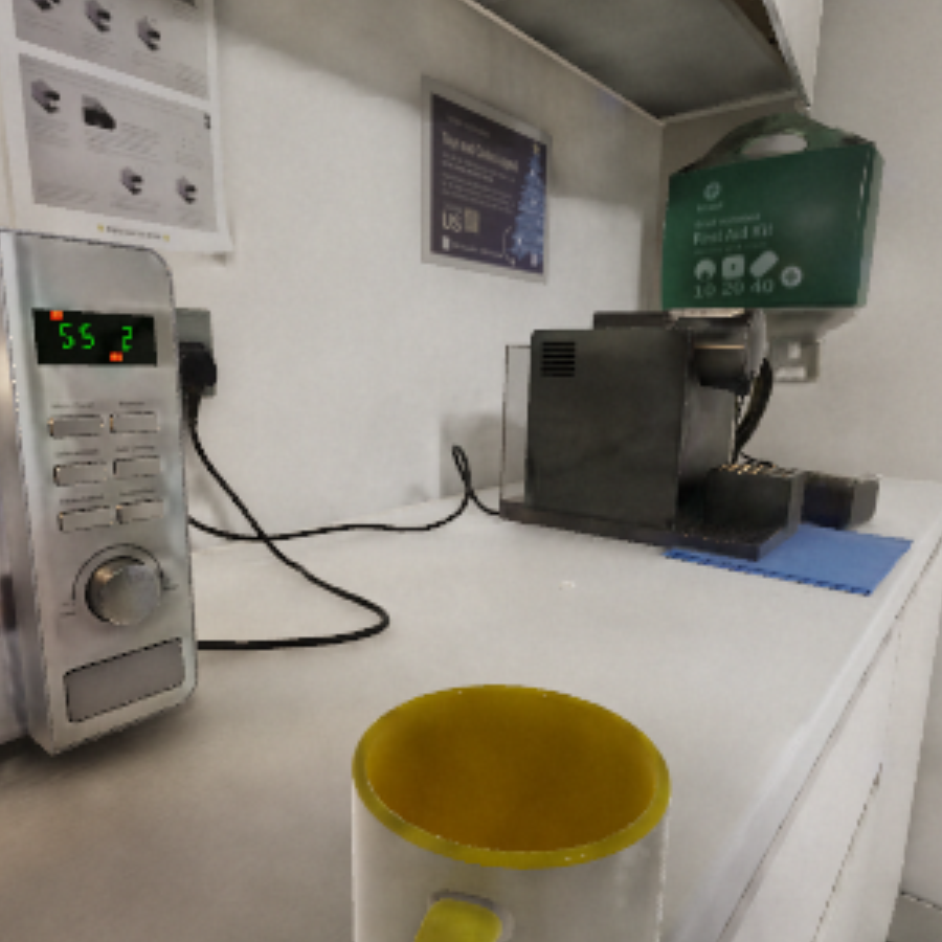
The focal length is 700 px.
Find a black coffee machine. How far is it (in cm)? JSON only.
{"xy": [604, 425], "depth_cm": 77.8}
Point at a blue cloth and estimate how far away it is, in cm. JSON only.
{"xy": [861, 573], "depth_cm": 66.3}
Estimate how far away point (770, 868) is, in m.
0.37
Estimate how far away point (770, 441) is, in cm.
137.4
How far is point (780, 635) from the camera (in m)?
0.52
